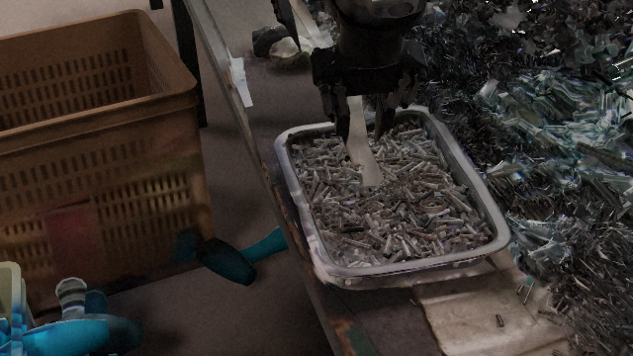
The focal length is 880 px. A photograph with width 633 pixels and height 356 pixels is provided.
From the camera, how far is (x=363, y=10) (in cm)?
60.3

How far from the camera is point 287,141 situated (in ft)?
3.081

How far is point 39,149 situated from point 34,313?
0.341 m

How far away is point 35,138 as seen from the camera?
56.31 inches

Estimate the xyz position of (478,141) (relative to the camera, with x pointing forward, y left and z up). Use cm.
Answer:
(91.0, -16.7, 3.7)

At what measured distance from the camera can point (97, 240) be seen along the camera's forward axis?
5.206 feet

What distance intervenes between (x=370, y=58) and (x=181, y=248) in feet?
3.538

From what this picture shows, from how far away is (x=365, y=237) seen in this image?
802 millimetres

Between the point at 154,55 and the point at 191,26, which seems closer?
the point at 154,55

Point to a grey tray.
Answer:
(497, 223)

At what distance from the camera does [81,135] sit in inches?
57.66

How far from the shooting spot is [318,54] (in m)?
0.696

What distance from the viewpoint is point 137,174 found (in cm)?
154.8

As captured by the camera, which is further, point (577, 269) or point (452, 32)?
point (452, 32)

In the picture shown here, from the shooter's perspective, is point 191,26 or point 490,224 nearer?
point 490,224

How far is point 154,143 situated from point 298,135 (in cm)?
63.4

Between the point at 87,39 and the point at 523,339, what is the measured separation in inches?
51.42

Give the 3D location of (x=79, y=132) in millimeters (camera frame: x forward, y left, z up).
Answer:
(1455, 391, 76)
